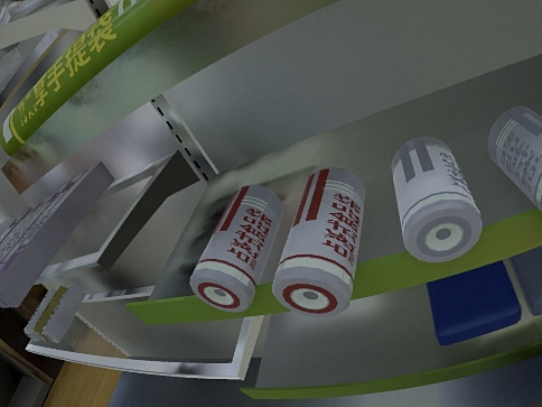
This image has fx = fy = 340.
The real-world width of the white bag roll at (307, 258) is close to 0.048 m.
From where the picture was taken, the cling wrap box at (24, 262) is about 0.359 m away.
The distance from the camera to the white bag roll at (307, 258) is 0.200 m.
